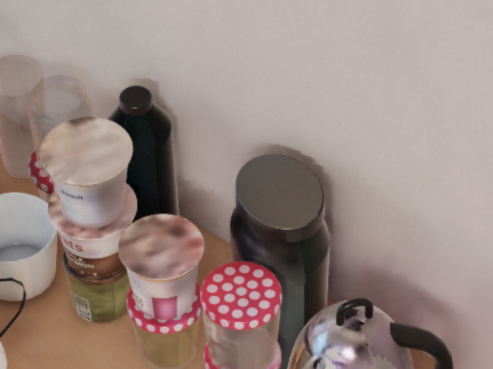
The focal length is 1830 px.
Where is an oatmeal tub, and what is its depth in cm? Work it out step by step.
Pixel: (158, 239)
Endpoints: (150, 216), (184, 312)
Size in pixels = √((184 − 150)² + (312 − 216)²) = 102 px
Physical size ≈ 10.4 cm
Depth = focal length × physical size / size in pixels = 1830 × 10.4 / 102 = 186.6 cm
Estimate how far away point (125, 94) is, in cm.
187.6
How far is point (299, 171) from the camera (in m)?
1.79
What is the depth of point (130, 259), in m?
1.80
